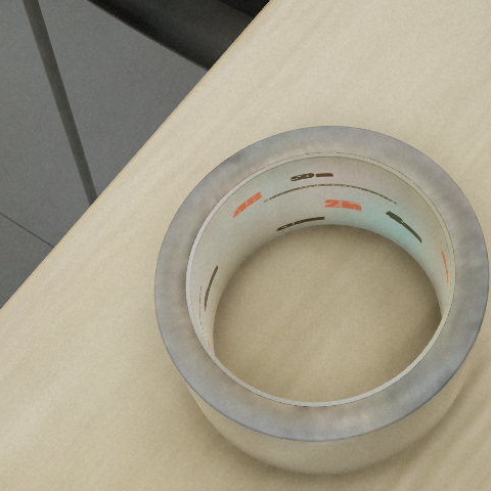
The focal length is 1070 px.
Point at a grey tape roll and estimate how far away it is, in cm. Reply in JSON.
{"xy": [293, 194], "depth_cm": 33.4}
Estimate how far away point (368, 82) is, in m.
0.377
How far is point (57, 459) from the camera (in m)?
0.339
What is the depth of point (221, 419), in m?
0.299
